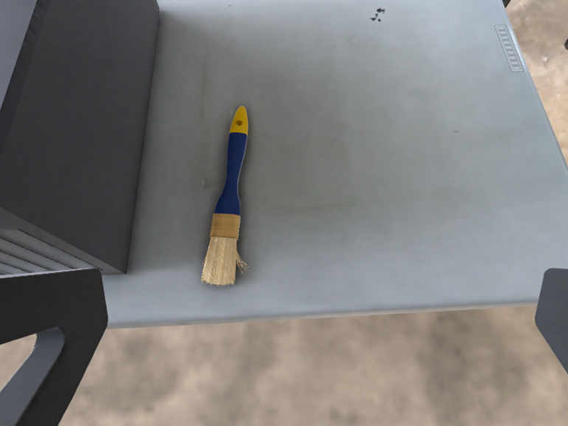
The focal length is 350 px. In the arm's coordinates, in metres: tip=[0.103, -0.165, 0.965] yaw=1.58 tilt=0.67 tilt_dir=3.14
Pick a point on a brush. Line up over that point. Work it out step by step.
Brush: pixel (220, 251)
Spot straight below the gripper: (289, 353)
Gap right in the image: about -0.068 m
Gap up in the image: about 0.078 m
Image right, in the arm's axes = (cos(yaw), sin(yaw)) = (cos(1.58), sin(1.58)) = (-0.009, 1.000)
Image up, in the arm's axes = (-sin(yaw), cos(yaw)) = (-1.000, -0.009)
Move = gap right * image right + gap up * image up = -0.068 * (-0.009, 1.000) + 0.078 * (-1.000, -0.009) = (-0.077, -0.069) m
New position = tip + move = (0.103, -0.165) + (-0.077, -0.069) = (0.026, -0.234) m
Distance to move = sqrt((-0.077)^2 + (-0.069)^2) = 0.103 m
Lined up before the move (within 0.02 m)? 0.103 >= 0.02, so no
